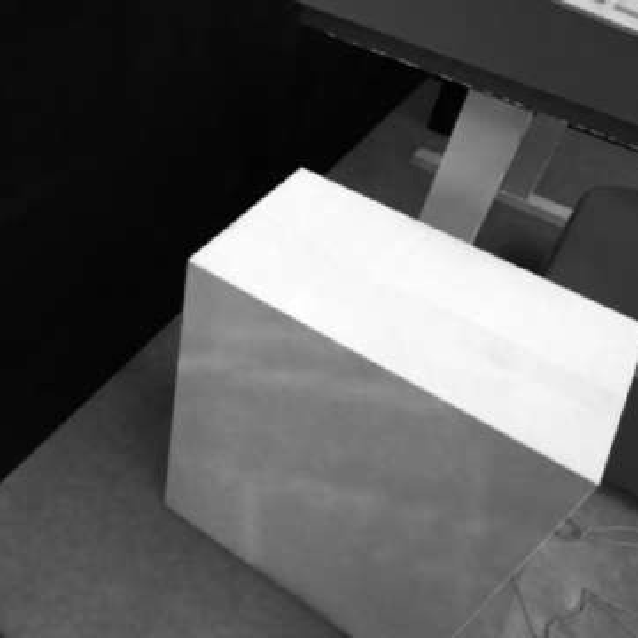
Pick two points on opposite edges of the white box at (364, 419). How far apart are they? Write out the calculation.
True size ≈ 48.6 cm
Edges: (180, 335), (570, 513)
Apparent size = √((570 - 180)² + (513 - 335)²) = 429 px
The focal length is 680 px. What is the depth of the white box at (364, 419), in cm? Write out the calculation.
Distance from the camera = focal length × true size / apparent size = 680 × 48.6 / 429 = 77.0 cm
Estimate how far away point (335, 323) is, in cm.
74.9
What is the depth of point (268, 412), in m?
0.872
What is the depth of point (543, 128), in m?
1.844
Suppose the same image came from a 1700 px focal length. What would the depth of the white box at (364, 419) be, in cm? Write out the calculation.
Distance from the camera = focal length × true size / apparent size = 1700 × 48.6 / 429 = 192.6 cm
